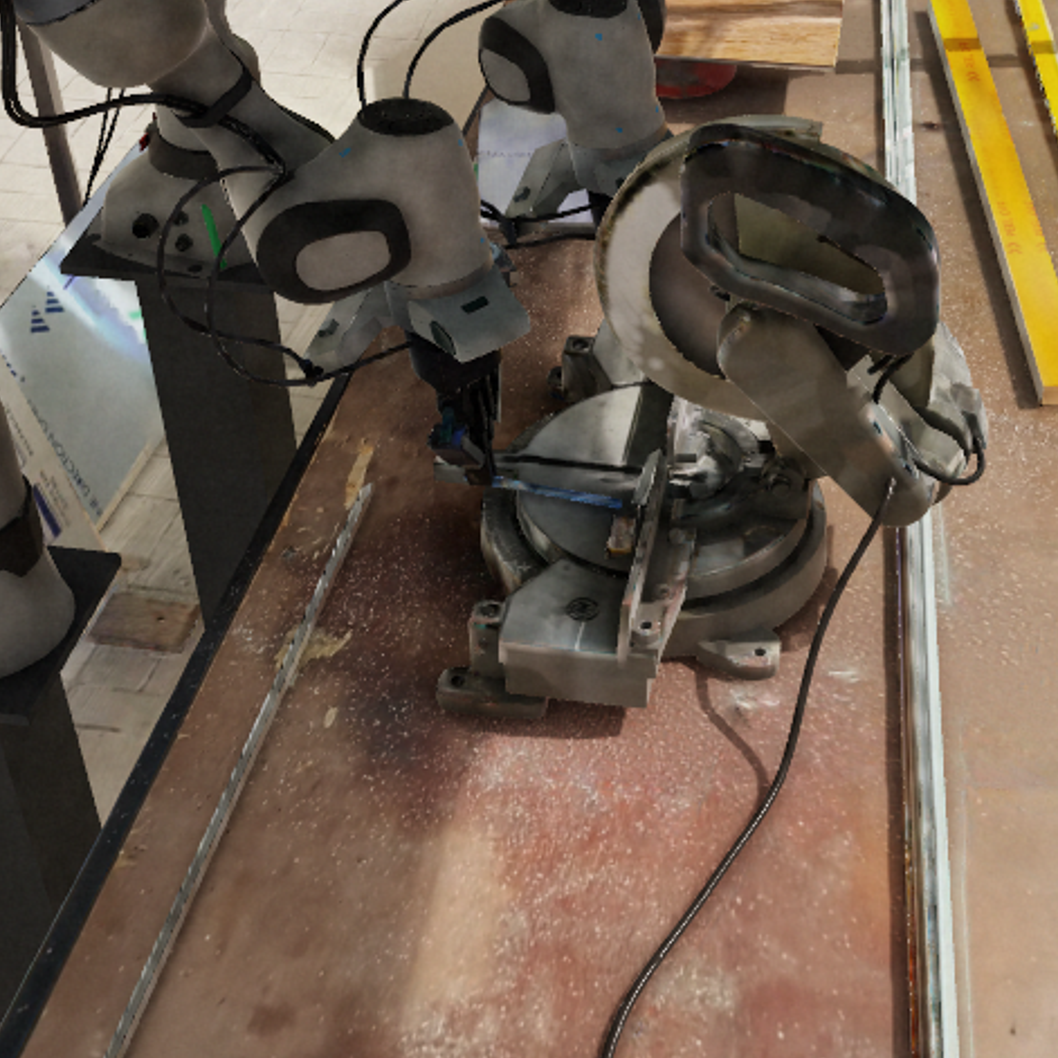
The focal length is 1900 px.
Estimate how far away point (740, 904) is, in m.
1.42
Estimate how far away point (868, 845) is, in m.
1.47
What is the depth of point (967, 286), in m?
2.07
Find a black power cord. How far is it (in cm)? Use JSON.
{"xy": [865, 537], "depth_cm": 150.3}
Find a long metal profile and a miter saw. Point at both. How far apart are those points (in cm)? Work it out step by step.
Long metal profile: at (919, 834), depth ≈ 146.6 cm
Miter saw: at (776, 254), depth ≈ 150.5 cm
Gap in the image plane ≈ 46.4 cm
Depth gap = 150.5 − 146.6 = 3.9 cm
Straight-line distance = √(gap in the image plane² + depth gap²) = √(46.4² + 3.9²) = 46.6 cm
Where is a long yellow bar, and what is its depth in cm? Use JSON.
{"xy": [1018, 250], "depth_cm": 208.4}
